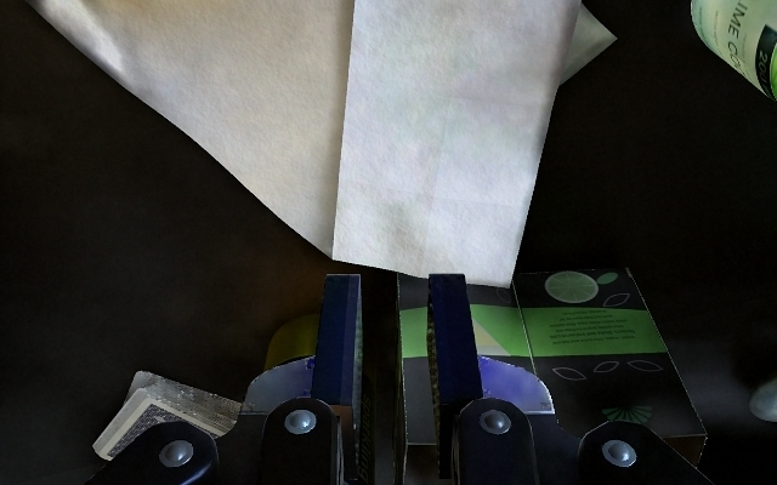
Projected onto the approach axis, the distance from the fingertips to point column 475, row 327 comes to 11.0 centimeters.
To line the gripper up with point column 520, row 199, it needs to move 5.6 centimeters right.
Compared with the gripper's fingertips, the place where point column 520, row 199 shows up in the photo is higher.
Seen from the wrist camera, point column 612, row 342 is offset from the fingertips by 9.3 centimeters right.
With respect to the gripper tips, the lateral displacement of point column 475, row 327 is 3.7 centimeters right.
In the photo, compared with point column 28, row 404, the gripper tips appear higher.
